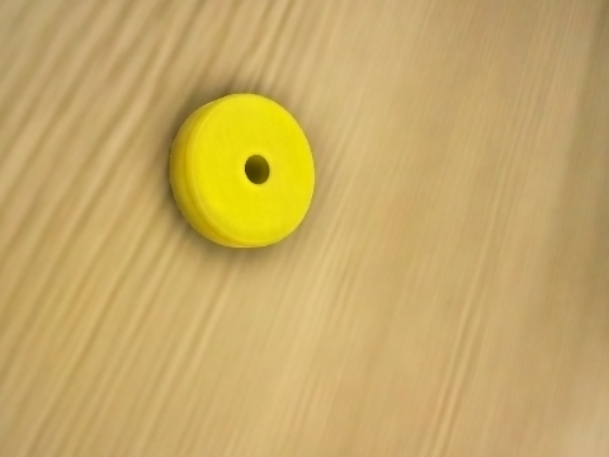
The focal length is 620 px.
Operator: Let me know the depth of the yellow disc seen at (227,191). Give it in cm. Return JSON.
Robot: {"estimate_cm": 14.5}
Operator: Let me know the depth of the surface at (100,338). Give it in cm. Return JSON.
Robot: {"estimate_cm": 13.6}
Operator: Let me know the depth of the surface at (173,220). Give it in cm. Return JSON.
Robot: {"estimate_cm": 14.8}
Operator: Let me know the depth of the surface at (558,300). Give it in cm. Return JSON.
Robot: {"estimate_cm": 25.5}
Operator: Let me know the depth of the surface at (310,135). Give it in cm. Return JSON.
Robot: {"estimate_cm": 17.5}
